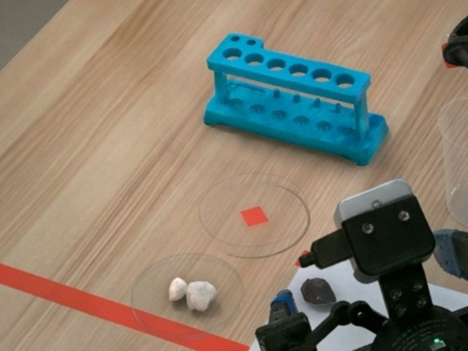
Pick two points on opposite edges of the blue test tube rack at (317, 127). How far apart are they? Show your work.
Physical size ≈ 16.4 cm
Edge pixels: (214, 77), (386, 122)
Apparent size = √((386 - 214)² + (122 - 77)²) = 178 px
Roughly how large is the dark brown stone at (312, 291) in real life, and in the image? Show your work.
Physical size ≈ 2.6 cm
Edge pixels: (300, 291), (332, 291)
Apparent size = 332 - 300 = 32 px
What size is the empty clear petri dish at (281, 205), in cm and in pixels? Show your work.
Physical size ≈ 9.9 cm
Edge pixels: (198, 215), (310, 215)
Apparent size = 310 - 198 = 112 px
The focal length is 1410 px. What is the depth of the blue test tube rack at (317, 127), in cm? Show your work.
Depth = focal length × physical size / apparent size = 1410 × 16.4 / 178 = 129.9 cm
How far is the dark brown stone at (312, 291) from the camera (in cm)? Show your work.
Depth = focal length × physical size / apparent size = 1410 × 2.6 / 32 = 114.6 cm
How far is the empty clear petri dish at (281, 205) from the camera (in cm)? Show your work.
Depth = focal length × physical size / apparent size = 1410 × 9.9 / 112 = 124.6 cm
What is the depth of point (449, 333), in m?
0.723
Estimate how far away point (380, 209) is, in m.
0.726
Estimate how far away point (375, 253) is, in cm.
72.0
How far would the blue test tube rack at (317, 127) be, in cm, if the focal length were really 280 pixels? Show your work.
Depth = focal length × physical size / apparent size = 280 × 16.4 / 178 = 25.8 cm
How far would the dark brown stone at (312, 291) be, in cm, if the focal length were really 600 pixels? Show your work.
Depth = focal length × physical size / apparent size = 600 × 2.6 / 32 = 48.8 cm
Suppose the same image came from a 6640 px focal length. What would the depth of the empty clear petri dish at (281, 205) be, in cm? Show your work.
Depth = focal length × physical size / apparent size = 6640 × 9.9 / 112 = 586.9 cm
